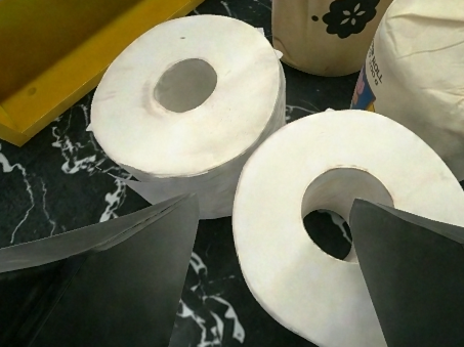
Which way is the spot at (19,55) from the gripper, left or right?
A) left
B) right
A
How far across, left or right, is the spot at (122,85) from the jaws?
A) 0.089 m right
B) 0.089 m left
B
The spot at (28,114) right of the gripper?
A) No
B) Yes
A
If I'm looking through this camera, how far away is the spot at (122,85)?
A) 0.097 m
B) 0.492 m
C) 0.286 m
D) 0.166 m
D
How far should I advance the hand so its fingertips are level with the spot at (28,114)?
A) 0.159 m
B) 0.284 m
A
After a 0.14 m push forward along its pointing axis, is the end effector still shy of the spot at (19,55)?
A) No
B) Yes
B
